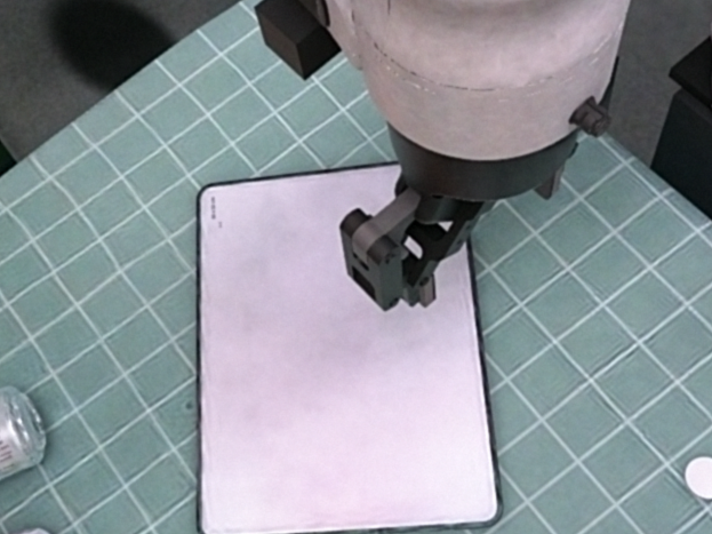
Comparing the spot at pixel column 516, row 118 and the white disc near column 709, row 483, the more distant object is the white disc near column 709, row 483.
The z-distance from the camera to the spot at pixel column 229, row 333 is 813 millimetres.
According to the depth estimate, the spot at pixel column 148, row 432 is 795 millimetres from the camera.
